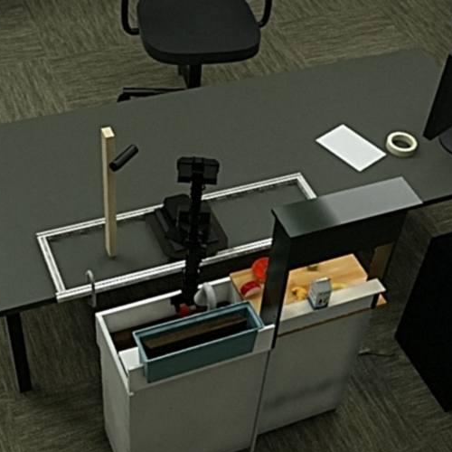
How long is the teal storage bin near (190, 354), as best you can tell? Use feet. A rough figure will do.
Probably 1 foot.

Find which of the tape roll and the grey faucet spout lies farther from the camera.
the tape roll

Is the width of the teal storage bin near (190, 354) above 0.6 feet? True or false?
false

